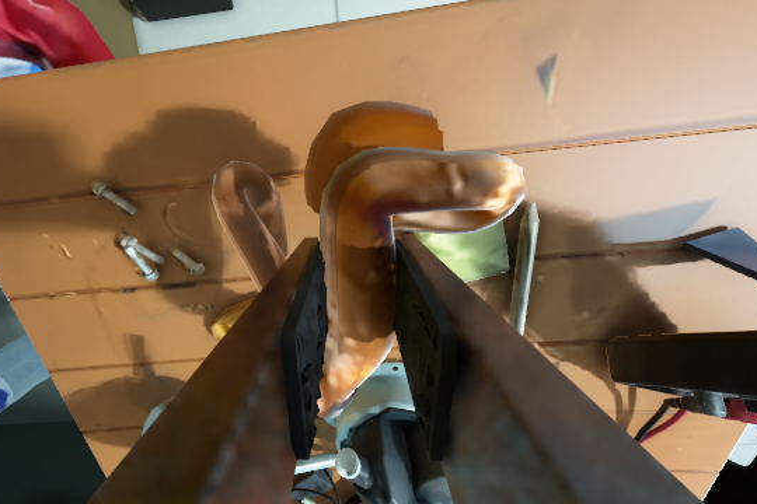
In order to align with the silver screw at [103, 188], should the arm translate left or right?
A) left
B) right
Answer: A
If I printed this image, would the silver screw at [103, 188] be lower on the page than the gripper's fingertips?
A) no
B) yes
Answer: A
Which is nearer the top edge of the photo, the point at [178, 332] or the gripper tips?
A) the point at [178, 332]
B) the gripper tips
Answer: B
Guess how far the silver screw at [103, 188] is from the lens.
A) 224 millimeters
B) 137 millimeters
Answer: B
